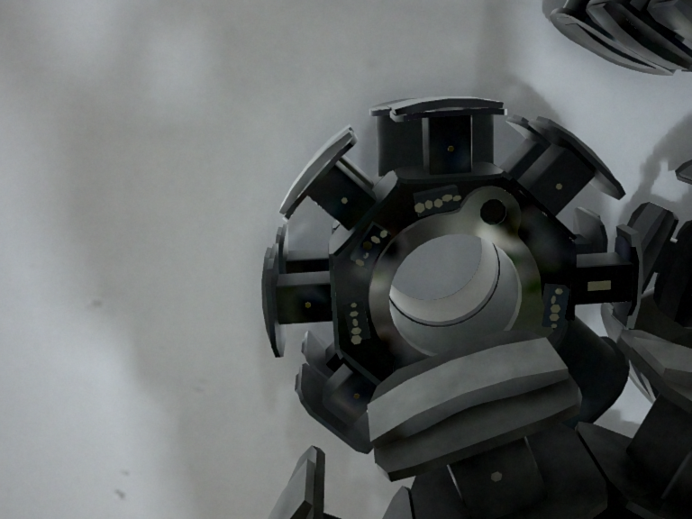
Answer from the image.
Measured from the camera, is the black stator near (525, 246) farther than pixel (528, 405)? yes
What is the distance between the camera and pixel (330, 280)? around 15.2 cm
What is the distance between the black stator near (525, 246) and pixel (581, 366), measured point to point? around 3.0 cm
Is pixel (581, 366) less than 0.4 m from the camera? yes
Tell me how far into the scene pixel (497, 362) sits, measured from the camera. around 8.1 cm
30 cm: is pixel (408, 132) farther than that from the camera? no
